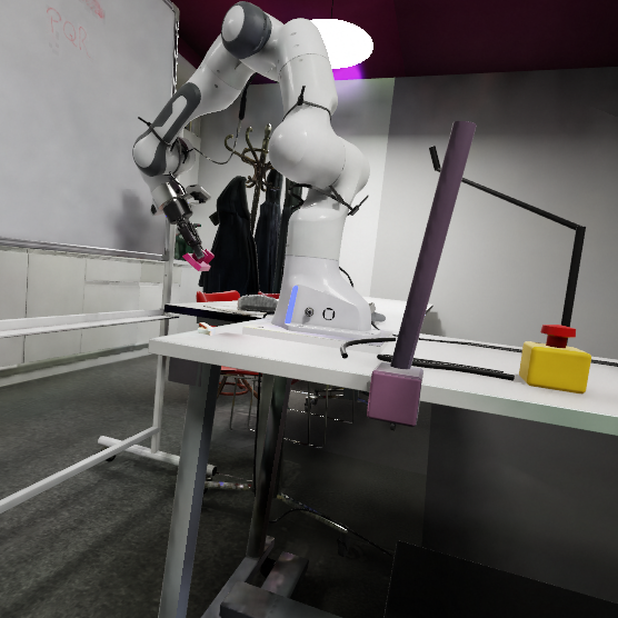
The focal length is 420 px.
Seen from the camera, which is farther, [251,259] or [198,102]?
[251,259]

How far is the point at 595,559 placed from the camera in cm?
147.8

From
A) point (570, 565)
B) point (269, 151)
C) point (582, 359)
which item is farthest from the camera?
point (570, 565)

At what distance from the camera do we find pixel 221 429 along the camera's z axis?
2264mm

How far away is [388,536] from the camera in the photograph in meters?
1.469

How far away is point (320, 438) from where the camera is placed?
2297 millimetres

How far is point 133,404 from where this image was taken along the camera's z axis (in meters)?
2.509

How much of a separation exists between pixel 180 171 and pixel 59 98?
0.344 metres

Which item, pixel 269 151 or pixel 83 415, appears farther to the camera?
pixel 83 415

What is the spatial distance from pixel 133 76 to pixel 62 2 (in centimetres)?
27.4

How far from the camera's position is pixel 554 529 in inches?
64.64

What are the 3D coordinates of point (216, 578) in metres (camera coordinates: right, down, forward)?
(-0.261, 0.758, 1.170)

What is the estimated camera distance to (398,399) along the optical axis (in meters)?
0.510

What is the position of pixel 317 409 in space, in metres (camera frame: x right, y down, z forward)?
(0.054, 0.669, 2.798)

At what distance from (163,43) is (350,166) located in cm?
106.0

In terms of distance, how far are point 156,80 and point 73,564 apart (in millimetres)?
1524

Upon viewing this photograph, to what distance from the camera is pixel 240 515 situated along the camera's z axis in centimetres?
148.9

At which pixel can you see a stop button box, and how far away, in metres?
[535, 369], 0.573 metres
